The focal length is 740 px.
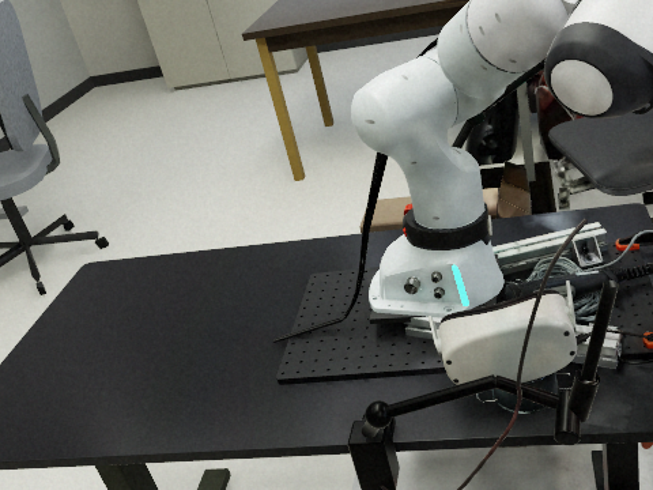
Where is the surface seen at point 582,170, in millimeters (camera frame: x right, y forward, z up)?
(725, 2051, 210)

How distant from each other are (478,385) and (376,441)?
7.64 inches

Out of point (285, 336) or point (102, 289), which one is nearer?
point (285, 336)

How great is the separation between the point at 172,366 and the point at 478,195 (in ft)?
1.983

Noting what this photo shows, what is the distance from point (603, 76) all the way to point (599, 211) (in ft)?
2.483

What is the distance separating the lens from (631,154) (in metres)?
2.019

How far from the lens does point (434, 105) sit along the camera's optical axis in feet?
3.251

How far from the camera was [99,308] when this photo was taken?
1.530 m

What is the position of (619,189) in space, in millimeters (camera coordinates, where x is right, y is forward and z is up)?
(775, 1911, 146)

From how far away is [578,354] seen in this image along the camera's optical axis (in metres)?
1.040

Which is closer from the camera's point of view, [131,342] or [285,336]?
[285,336]

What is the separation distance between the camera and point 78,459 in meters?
1.150

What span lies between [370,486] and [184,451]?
0.288 meters

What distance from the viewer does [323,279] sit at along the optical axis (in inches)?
55.23

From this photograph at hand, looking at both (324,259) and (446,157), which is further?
(324,259)

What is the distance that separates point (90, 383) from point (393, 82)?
75.3 cm

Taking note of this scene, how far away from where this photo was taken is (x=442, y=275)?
113.6 centimetres

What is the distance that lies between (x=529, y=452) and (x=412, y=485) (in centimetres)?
30.8

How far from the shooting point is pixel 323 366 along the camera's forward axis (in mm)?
1178

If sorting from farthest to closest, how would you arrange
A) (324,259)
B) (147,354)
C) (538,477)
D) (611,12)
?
(538,477), (324,259), (147,354), (611,12)

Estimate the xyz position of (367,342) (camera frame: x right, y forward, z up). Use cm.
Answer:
(6.8, 120.5, -15.9)

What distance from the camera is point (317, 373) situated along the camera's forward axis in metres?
1.166

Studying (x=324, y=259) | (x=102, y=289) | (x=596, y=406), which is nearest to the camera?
(x=596, y=406)
